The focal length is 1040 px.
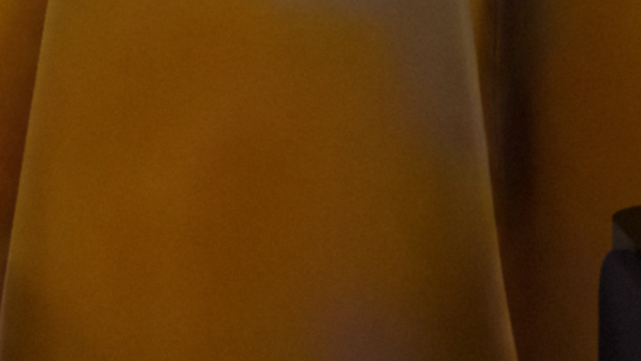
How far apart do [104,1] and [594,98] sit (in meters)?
0.12

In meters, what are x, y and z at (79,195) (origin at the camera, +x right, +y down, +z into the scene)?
(-0.032, 0.002, 0.138)

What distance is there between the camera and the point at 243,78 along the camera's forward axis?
0.14 meters

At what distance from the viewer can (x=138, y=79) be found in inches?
5.66

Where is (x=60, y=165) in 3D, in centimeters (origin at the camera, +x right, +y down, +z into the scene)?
(-3.6, -0.2, 14.3)

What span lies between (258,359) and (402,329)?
0.062 ft

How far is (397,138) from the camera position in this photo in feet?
0.47

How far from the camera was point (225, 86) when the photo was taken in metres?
0.14

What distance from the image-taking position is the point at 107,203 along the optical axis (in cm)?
13.6

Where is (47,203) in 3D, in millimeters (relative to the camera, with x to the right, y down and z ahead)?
(-37, 3, 141)

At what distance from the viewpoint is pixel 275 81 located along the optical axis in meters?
0.14

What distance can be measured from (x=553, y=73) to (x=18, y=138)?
120 millimetres

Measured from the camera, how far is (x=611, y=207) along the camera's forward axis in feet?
0.71

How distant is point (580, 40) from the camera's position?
0.785 feet

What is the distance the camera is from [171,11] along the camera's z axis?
0.486ft
